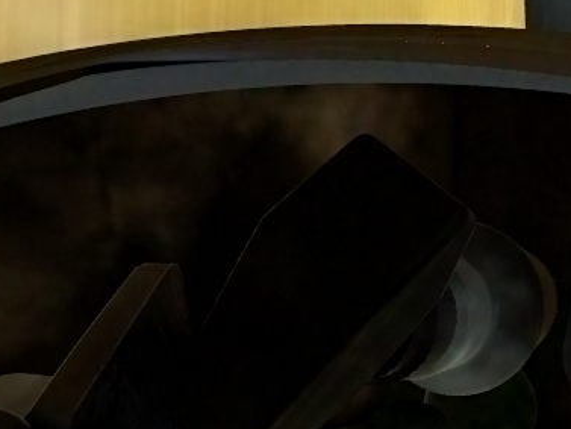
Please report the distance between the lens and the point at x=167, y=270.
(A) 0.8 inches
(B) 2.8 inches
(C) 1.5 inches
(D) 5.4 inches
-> B
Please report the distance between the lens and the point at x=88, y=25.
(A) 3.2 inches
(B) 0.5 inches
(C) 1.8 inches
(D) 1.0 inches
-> A
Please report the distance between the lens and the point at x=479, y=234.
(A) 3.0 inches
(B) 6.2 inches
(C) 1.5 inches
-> B
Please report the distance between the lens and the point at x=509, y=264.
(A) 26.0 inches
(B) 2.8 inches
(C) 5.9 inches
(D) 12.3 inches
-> C
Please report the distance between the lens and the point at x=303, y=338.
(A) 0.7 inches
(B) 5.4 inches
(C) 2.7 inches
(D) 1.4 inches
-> C
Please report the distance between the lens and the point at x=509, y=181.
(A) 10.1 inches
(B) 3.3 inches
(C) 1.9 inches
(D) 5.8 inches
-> A
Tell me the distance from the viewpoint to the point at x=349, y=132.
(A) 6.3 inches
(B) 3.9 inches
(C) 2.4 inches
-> A
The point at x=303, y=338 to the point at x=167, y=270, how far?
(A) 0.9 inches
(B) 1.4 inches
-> A
